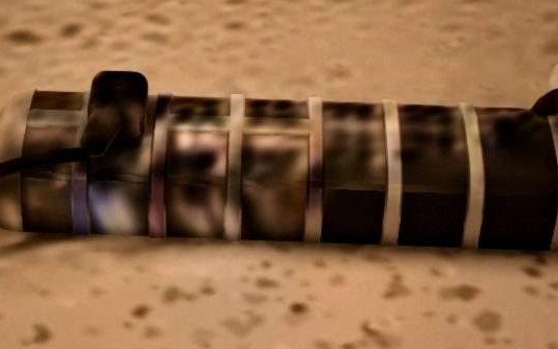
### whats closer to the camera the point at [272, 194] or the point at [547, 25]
point at [272, 194]

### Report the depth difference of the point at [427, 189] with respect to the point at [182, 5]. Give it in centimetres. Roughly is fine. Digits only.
-17

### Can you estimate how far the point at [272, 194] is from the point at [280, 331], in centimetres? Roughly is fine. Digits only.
6

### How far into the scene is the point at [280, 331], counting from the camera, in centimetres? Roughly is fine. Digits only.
68

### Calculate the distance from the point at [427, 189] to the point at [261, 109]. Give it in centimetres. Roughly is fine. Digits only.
8

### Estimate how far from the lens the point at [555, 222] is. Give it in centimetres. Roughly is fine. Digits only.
72

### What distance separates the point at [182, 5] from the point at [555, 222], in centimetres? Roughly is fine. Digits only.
25

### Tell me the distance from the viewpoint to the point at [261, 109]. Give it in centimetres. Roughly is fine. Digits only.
74

